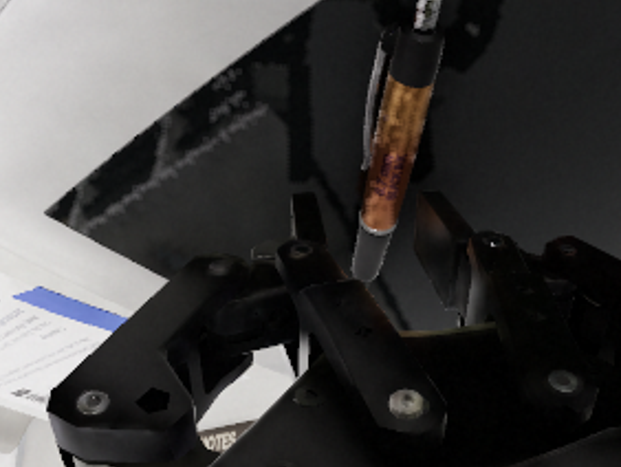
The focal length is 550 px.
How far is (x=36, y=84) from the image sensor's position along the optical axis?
0.13 metres

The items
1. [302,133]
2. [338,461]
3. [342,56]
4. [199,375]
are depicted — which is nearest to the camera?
[338,461]

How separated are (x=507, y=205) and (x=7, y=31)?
167 mm

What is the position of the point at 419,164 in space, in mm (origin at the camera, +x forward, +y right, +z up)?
(166, 34, 21)

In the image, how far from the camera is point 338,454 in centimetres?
7.4

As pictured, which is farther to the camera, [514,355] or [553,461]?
[514,355]

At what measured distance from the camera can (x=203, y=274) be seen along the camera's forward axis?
115mm

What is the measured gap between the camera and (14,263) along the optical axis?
0.23m

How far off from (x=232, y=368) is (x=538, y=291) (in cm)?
6.8

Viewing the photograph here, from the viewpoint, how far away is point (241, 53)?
12.9cm

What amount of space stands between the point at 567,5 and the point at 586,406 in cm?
9.7

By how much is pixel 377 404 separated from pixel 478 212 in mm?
129

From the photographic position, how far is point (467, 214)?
7.47 inches

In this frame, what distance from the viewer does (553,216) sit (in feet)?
0.64

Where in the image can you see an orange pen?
(421, 36)

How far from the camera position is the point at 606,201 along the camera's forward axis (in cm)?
18.9

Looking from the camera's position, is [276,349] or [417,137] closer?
[417,137]

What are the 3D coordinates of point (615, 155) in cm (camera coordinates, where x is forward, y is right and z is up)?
(16.8, 10.6, 2.5)
